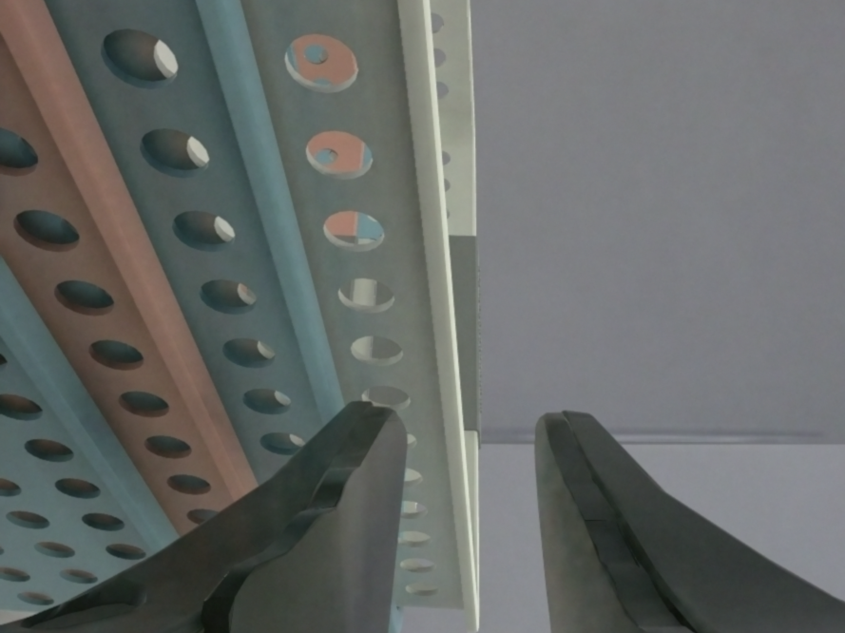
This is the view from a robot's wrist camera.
Q1. How far forward of the tool tip is the surface at (377,295), along the tool axis? Tell me briefly.
A1. Estimated 133 millimetres.

Q2. Could you tell me how far to the left or right the surface at (37,45) is from the fingers? Tell me briefly.
A2. 46 millimetres to the left or so.

Q3. How far do the fingertips need to slide left or right to match up with the surface at (182,332)? Tell me briefly.
A3. I'd say 44 millimetres to the left.

Q4. I need the approach-axis distance from the fingertips to the surface at (37,45). Tell me briefly.
A4. About 9 millimetres.

Q5. Tell me the sideways offset of the surface at (377,295) relative to the end effector. Tell me briefly.
A5. For the surface at (377,295): 32 millimetres to the left.

